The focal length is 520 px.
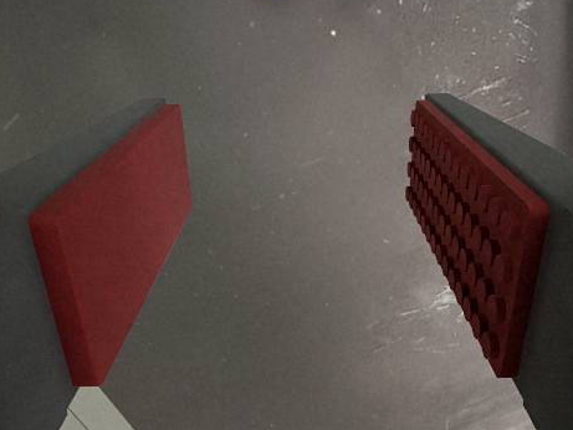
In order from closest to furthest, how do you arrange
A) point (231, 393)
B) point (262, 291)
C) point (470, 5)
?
1. point (470, 5)
2. point (262, 291)
3. point (231, 393)

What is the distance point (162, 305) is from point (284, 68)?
113 millimetres

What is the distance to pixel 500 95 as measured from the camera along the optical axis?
0.19 m

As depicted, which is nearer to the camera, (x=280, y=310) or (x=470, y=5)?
(x=470, y=5)

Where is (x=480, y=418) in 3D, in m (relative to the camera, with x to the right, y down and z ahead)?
(0.096, 0.101, 0.248)

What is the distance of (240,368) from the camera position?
0.785ft

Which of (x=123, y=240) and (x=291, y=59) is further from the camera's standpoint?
(x=291, y=59)

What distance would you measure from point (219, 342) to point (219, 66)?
0.12 meters

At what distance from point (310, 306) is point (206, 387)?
6.7 centimetres

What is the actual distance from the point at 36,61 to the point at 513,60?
16.7cm

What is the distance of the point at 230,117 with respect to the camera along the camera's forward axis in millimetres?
194

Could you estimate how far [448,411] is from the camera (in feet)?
0.81

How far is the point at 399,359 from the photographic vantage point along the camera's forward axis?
0.23m

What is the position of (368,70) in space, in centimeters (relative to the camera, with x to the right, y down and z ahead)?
(2.9, -5.1, 18.6)

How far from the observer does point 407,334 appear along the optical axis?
23.0cm

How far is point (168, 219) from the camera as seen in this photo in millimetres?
91

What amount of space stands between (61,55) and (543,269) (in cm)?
18.2

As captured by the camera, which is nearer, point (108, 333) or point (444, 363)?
point (108, 333)

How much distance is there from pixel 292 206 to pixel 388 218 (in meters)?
0.04

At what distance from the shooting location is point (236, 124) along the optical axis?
195 millimetres

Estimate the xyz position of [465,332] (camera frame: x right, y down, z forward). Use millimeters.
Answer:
(81, 53, 228)

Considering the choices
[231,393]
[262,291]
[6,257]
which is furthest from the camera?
[231,393]

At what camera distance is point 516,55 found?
0.597 ft
